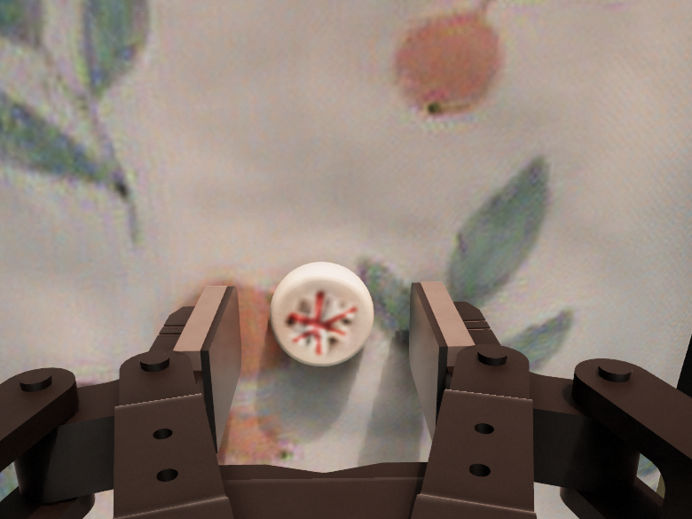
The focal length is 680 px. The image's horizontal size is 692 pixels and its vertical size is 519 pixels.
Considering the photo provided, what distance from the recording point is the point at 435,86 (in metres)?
0.15

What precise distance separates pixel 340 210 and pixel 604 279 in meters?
0.07

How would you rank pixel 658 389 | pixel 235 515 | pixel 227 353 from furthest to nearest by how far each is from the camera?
1. pixel 227 353
2. pixel 658 389
3. pixel 235 515

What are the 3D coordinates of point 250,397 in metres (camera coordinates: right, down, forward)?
(-0.025, 0.036, 0.173)

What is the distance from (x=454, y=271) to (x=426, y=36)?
5.3cm

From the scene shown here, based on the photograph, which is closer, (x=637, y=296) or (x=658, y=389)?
(x=658, y=389)

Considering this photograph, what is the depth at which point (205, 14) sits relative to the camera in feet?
0.47

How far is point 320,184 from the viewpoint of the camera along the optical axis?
0.511 ft

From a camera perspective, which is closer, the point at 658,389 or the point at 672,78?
the point at 658,389

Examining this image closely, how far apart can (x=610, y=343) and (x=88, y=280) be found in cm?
12.9

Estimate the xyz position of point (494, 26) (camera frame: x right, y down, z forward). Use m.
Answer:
(0.031, -0.048, 0.144)

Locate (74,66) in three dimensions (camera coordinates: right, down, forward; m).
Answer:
(-0.059, -0.042, 0.146)

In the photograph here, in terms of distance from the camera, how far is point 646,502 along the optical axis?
0.11 metres

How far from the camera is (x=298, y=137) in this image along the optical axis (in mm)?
152

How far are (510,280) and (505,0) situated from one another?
2.44 inches

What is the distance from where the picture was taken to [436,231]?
15.9cm

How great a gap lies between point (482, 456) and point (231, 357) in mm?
78

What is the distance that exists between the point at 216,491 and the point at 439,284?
0.290 ft

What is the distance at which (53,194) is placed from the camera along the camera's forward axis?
0.508ft

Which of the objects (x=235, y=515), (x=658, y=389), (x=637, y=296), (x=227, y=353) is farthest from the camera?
(x=637, y=296)

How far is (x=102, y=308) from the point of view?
0.541 feet

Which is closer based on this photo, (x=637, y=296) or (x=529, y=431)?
(x=529, y=431)

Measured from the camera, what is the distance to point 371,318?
15.8 cm
